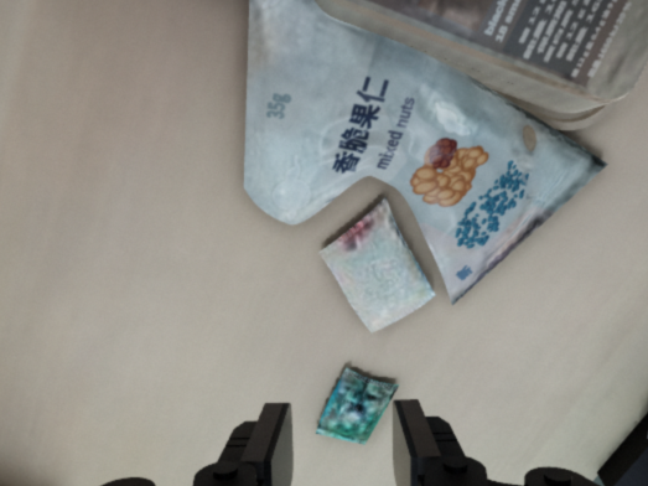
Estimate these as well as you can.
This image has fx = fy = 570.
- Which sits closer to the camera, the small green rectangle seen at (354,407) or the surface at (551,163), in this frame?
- The surface at (551,163)
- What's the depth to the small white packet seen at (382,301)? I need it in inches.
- Around 12.9 inches
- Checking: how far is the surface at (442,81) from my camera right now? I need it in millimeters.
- Around 267 millimeters
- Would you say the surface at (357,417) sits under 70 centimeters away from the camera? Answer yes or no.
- Yes
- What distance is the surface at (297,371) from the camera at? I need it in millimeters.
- Around 360 millimeters
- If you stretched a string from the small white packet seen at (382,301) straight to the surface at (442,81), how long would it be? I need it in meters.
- Around 0.127 meters
